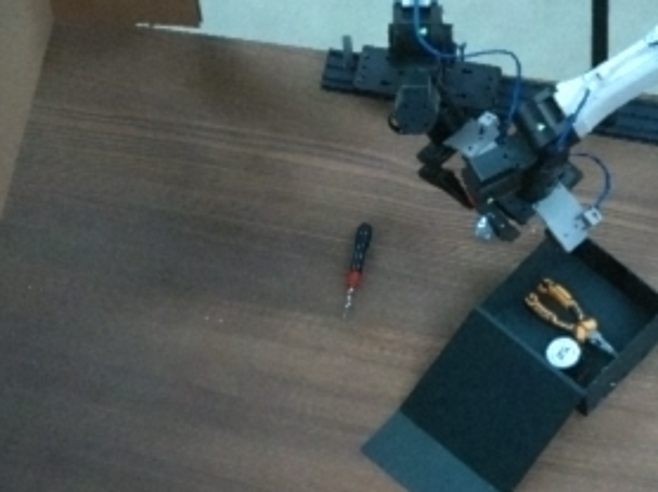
| the black container box at (x=446, y=460) to pixel (x=609, y=318) dist | 0.31 meters. |
| pixel (x=204, y=65) → pixel (x=271, y=79) length | 0.10 meters. |
| pixel (x=79, y=353) distance from pixel (x=285, y=88) | 0.50 meters. |
| the black container box at (x=446, y=460) distance from viewpoint | 4.46 meters. |
| lens-to-pixel (x=271, y=79) distance | 4.75 meters. |
